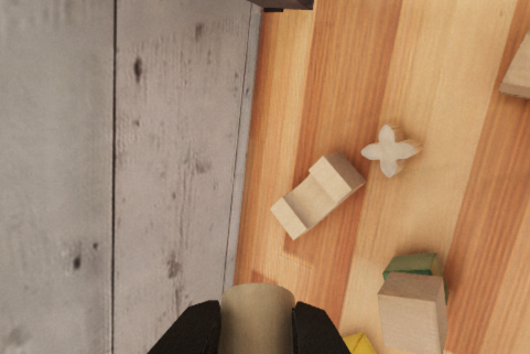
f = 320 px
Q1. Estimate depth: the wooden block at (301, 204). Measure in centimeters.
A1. Roughly 23.5 centimeters

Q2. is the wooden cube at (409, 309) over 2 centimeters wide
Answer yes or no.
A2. Yes

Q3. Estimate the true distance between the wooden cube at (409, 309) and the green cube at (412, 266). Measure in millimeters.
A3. Roughly 37 millimeters

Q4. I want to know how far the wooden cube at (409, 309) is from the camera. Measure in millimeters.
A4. Roughly 165 millimeters

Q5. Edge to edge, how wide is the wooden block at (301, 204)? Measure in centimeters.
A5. Roughly 2.9 centimeters

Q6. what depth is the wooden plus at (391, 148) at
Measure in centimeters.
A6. Roughly 19.3 centimeters

